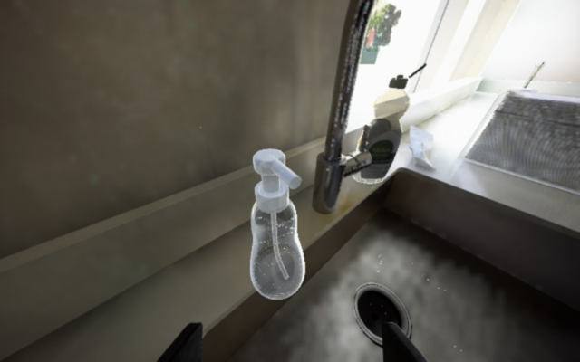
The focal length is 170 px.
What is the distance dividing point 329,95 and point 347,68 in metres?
0.141

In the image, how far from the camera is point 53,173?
15.5 centimetres

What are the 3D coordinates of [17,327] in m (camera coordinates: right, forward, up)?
(-0.270, 0.171, -0.145)

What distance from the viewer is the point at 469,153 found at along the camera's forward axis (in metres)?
0.502

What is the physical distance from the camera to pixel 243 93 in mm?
232

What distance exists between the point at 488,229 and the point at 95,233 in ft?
2.283

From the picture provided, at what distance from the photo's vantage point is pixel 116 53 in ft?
0.484

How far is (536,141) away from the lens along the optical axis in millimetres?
406

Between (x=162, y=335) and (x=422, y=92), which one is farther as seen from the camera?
(x=422, y=92)

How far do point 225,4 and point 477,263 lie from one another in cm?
69.2

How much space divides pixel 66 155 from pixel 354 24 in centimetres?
30.8

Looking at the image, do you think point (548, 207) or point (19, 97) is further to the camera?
point (548, 207)

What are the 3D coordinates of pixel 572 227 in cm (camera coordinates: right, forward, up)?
(50.9, 31.1, -8.4)

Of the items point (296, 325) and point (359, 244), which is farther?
point (359, 244)

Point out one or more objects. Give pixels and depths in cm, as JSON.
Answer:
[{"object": "crumpled white paper", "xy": [418, 137], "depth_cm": 56.3}, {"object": "clear pump soap dispenser", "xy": [275, 242], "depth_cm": 16.5}, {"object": "faucet spout", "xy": [351, 31], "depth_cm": 19.0}]

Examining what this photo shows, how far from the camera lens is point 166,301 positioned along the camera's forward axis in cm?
21.8

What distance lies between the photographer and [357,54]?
0.662 feet

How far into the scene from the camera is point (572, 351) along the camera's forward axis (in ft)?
0.969
